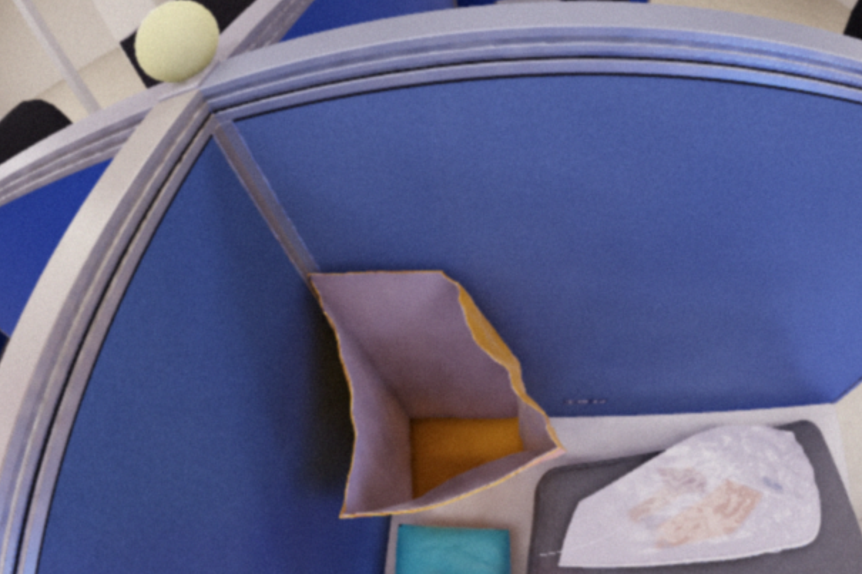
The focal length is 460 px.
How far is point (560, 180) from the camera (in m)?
0.24
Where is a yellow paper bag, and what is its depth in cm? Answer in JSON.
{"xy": [440, 342], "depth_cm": 39.2}
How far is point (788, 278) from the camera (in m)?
0.27
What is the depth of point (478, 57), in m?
0.18
